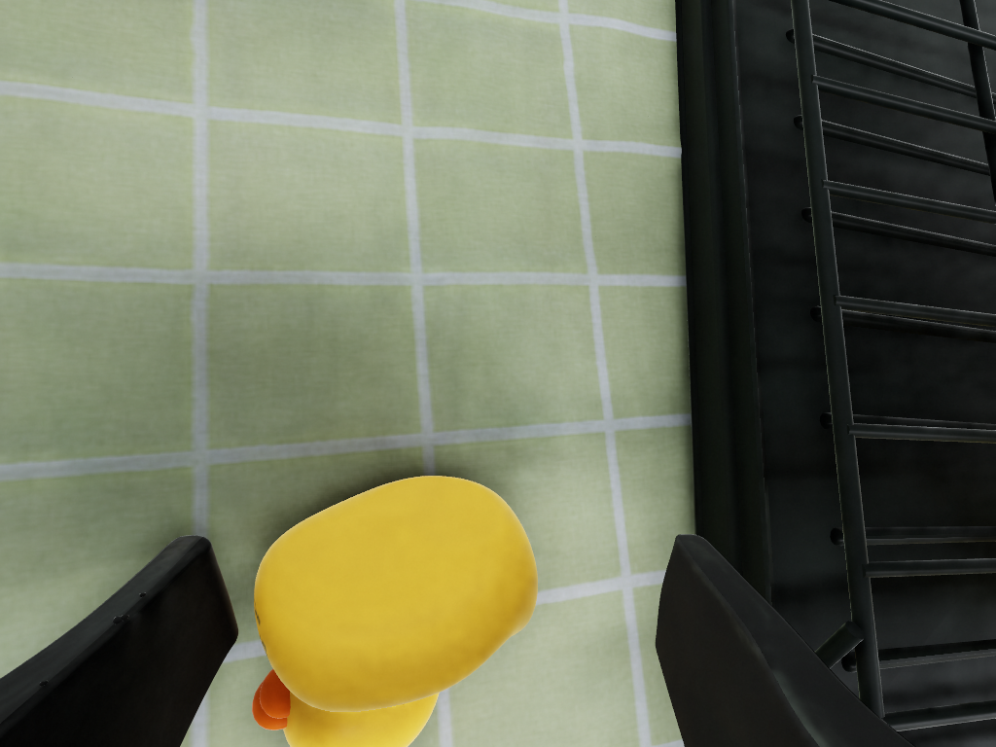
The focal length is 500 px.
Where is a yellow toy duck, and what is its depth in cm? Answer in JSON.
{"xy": [374, 622], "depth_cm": 6.9}
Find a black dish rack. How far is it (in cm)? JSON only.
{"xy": [868, 665], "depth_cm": 9.7}
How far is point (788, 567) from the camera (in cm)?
12.3
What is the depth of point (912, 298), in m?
0.15
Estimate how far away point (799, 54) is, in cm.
12.4
